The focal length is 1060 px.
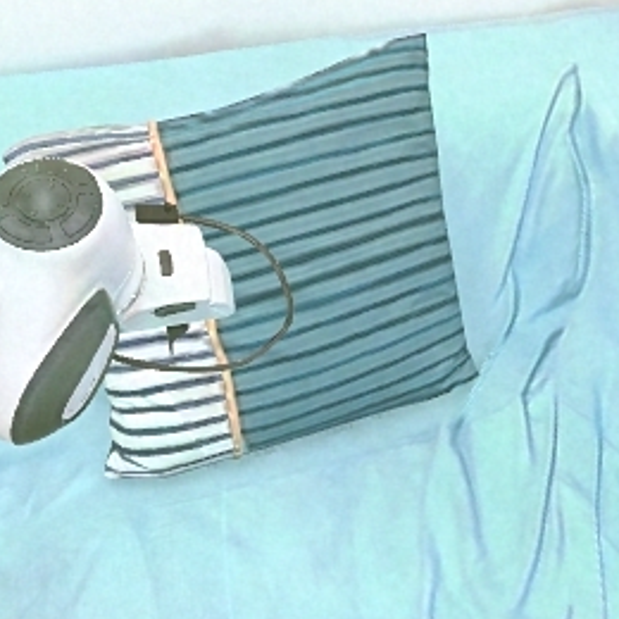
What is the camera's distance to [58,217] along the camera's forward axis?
666 mm

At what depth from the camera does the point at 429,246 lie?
4.015 ft

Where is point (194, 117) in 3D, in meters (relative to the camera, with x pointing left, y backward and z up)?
(0.125, -1.181, 0.213)

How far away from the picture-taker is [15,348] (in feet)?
2.207

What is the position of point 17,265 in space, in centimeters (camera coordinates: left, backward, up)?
(17.3, -66.4, 2.8)

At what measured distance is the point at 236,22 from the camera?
4.900ft

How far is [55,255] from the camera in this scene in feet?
2.170

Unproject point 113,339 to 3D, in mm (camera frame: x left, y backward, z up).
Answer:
(129, -738, -18)

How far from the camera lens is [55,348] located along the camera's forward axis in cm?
68.2

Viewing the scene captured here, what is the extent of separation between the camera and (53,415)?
69.3 centimetres

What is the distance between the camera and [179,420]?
1.232 m

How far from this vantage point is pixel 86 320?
2.285 feet
